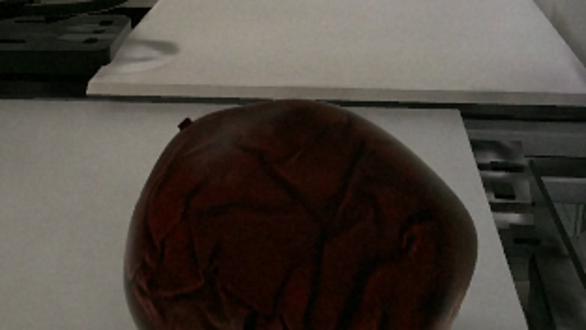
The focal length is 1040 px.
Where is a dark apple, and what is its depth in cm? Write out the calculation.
Location: (231, 270)
Opposite edges: (125, 242), (477, 242)
Size in pixels = 477 - 125 = 352 px
Real size ≈ 7.1 cm
Depth = focal length × real size / size in pixels = 1040 × 7.1 / 352 = 21.0 cm
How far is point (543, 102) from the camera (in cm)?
39.4
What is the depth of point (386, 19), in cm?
48.9
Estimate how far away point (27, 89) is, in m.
0.452
